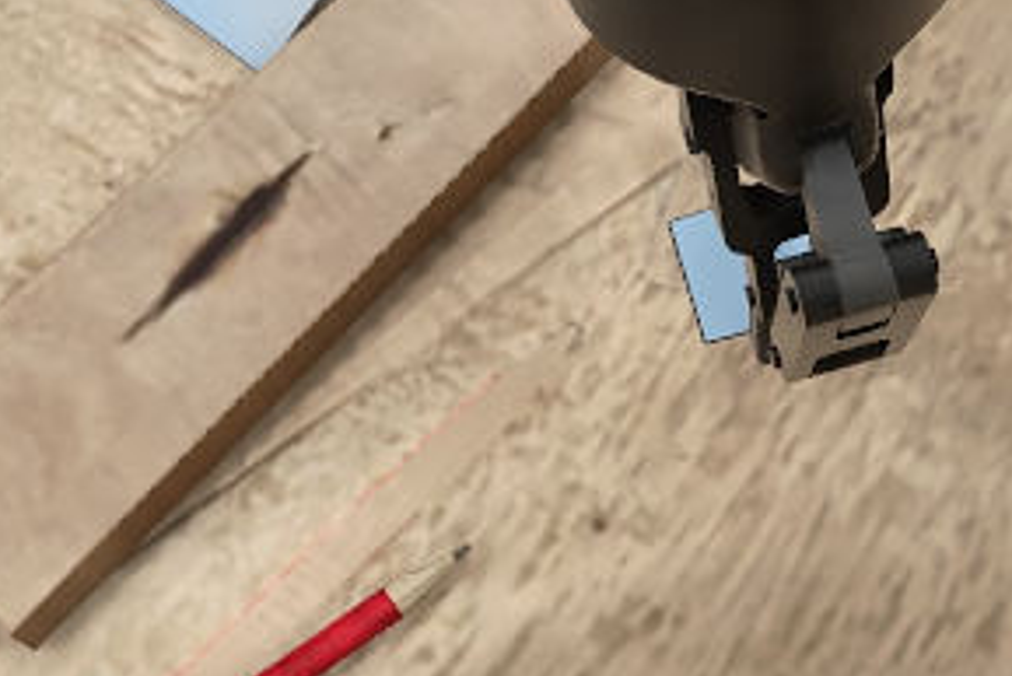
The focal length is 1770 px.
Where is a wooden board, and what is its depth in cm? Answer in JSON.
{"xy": [204, 302], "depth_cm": 46.1}
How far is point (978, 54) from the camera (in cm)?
45.1
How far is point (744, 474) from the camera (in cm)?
42.9
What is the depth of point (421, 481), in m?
0.449
